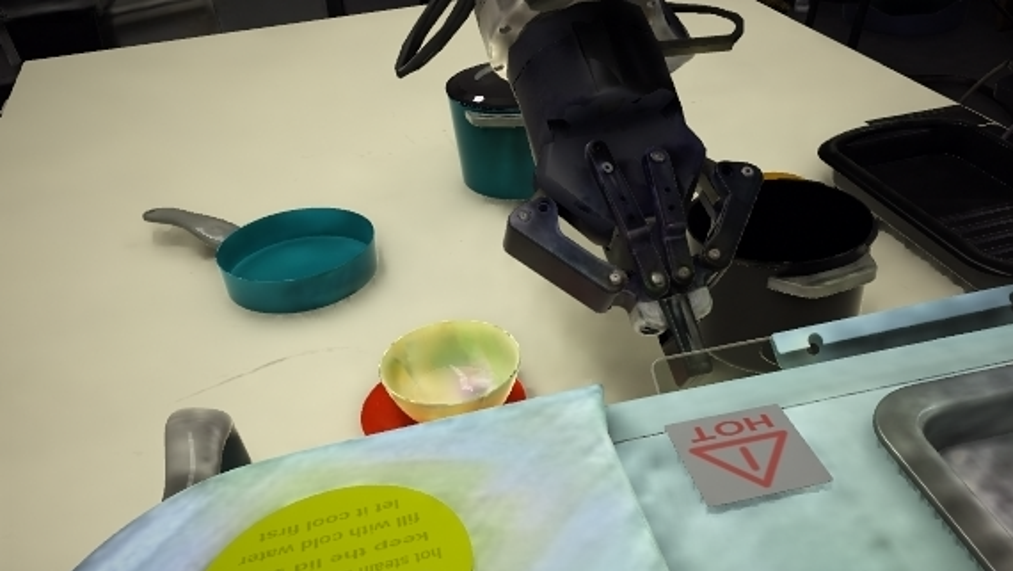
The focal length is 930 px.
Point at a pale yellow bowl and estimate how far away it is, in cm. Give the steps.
Position in the image: (445, 351)
Opposite edges: (382, 383), (520, 352)
Size in the image = √((520 − 382)² + (383 − 352)²) = 141 px
Real size ≈ 8.1 cm
Distance from the camera = focal length × real size / size in the image = 930 × 8.1 / 141 = 53.4 cm
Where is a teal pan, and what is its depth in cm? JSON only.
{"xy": [335, 253], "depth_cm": 71.9}
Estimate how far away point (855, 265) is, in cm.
52.4
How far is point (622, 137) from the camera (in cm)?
43.5
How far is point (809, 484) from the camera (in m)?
0.212
